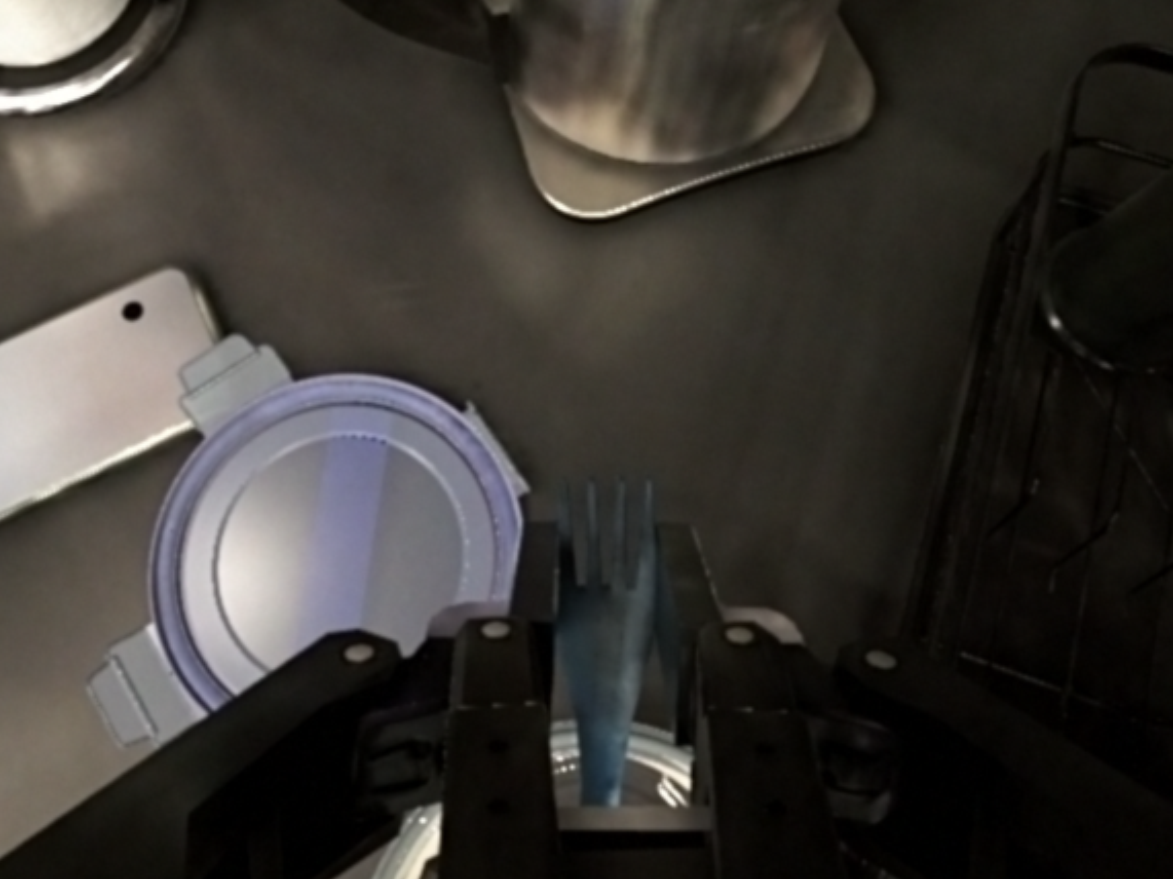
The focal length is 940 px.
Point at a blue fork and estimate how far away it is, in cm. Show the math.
Pixel: (613, 652)
Edges: (559, 640), (653, 640)
Apparent size = 653 - 559 = 94 px
True size ~ 1.8 cm
Distance from the camera = focal length * true size / apparent size = 940 * 1.8 / 94 = 18.0 cm
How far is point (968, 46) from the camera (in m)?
0.456
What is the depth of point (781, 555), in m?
0.381
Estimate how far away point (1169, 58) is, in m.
0.311
